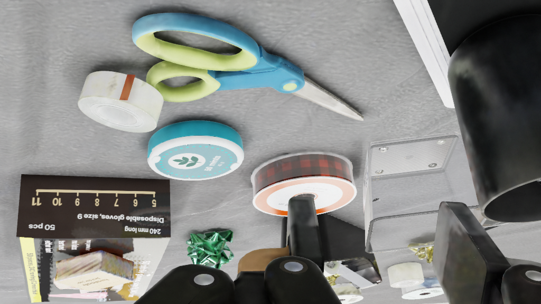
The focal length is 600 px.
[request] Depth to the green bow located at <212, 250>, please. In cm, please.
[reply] 69.7 cm
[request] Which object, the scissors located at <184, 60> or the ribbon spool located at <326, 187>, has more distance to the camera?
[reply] the ribbon spool
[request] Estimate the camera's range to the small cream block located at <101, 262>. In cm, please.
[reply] 53.3 cm
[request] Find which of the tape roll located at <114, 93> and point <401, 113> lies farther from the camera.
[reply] point <401, 113>
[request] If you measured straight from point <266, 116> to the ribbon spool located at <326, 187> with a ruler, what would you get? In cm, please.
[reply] 11.3 cm
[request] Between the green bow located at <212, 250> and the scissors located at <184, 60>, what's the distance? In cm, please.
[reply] 36.6 cm
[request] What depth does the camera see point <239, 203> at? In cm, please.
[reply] 63.6 cm
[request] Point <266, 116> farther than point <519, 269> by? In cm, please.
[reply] 34.8 cm
